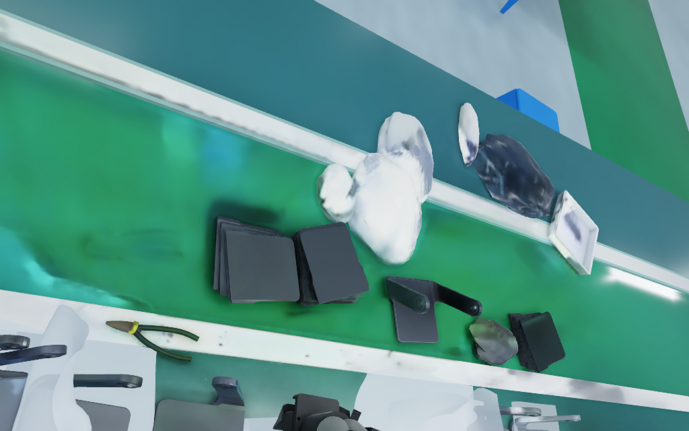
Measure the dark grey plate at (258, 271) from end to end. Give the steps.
Real size ≈ 12.6 cm
Opposite edges: (260, 235), (265, 301)
Size in the image = √((265 − 260)² + (301 − 235)²) = 66 px
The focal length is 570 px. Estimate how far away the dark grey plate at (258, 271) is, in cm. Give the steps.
Depth = focal length × real size ÷ size in the image = 570 × 12.6 ÷ 66 = 108.8 cm
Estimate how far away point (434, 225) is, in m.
1.455
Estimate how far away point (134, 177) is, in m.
1.009
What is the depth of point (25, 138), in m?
0.919
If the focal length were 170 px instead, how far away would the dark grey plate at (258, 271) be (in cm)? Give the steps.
Depth = focal length × real size ÷ size in the image = 170 × 12.6 ÷ 66 = 32.5 cm
